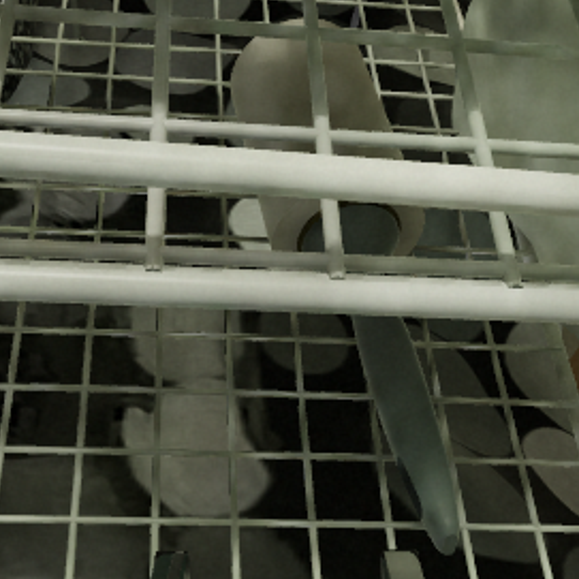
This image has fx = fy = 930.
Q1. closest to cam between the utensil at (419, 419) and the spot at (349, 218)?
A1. The utensil at (419, 419), it seems.

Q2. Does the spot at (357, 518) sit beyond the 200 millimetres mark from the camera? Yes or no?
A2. Yes.

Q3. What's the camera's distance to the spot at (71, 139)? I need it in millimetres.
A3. Close to 119 millimetres.

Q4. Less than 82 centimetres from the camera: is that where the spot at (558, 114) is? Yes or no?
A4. Yes.

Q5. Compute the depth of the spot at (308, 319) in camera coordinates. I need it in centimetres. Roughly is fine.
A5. It's about 55 centimetres away.

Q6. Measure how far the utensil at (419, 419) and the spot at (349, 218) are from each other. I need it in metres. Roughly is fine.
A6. Roughly 0.09 metres in a straight line.

